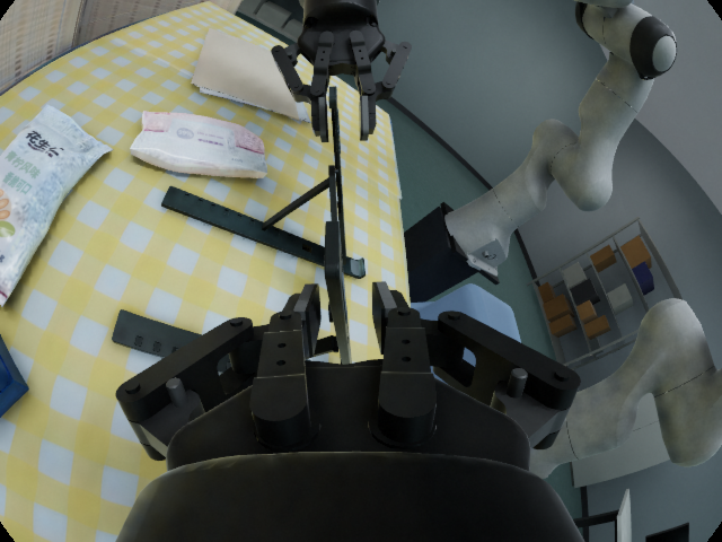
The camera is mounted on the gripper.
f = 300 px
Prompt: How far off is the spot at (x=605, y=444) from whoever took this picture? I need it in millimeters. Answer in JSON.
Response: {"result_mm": 277}

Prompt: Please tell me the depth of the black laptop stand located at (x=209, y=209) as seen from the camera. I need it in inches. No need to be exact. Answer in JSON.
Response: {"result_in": 12}

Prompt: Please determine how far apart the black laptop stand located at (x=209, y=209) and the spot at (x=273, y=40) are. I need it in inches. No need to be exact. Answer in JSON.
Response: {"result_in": 27}

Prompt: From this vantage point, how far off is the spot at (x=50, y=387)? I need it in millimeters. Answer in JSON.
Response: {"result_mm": 128}

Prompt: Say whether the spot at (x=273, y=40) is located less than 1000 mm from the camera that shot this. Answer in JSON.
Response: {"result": true}

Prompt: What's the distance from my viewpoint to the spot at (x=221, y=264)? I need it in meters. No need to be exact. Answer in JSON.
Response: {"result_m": 0.29}

